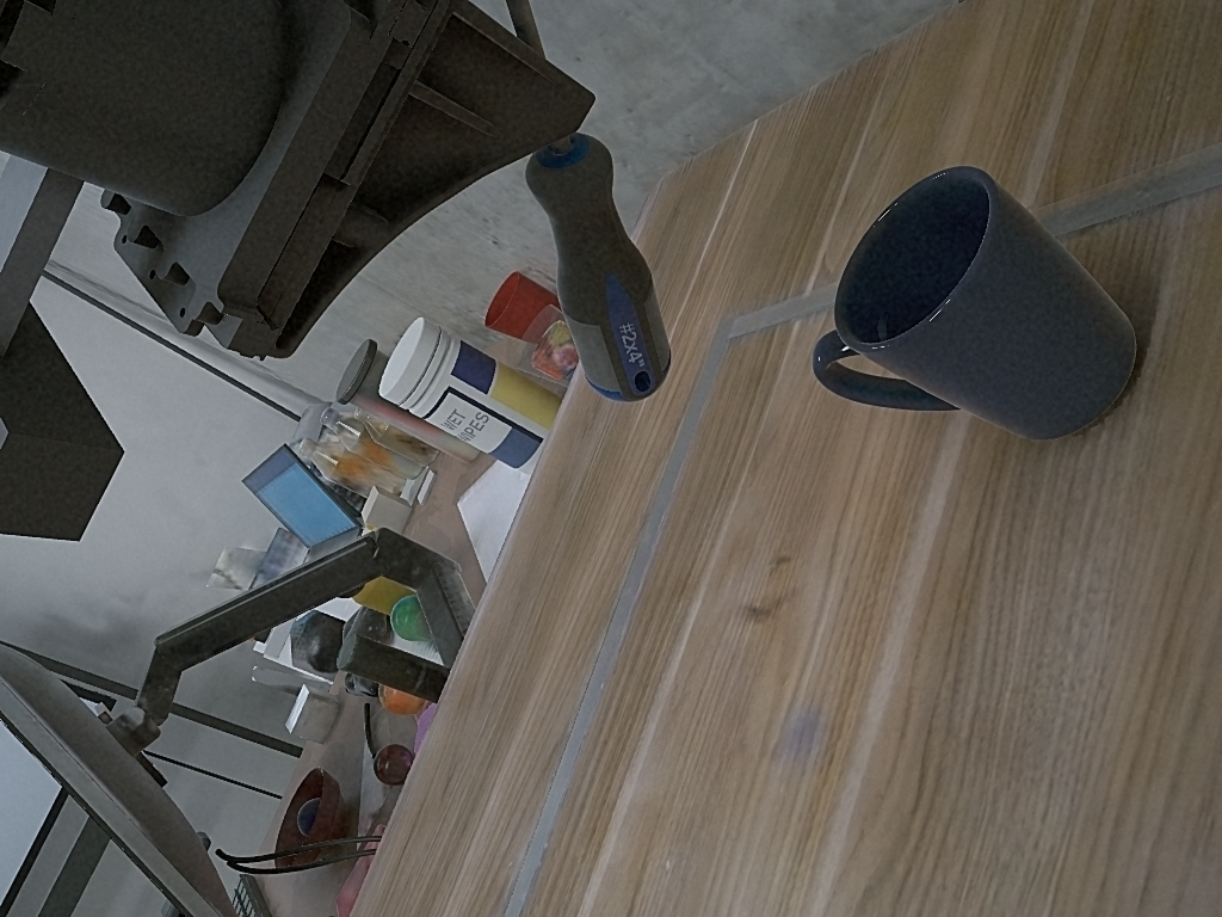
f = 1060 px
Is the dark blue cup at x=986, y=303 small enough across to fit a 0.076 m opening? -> no
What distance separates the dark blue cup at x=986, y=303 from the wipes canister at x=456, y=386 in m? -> 0.891 m
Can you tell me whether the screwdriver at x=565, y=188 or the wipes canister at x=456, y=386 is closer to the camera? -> the screwdriver
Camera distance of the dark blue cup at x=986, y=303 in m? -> 0.396 m
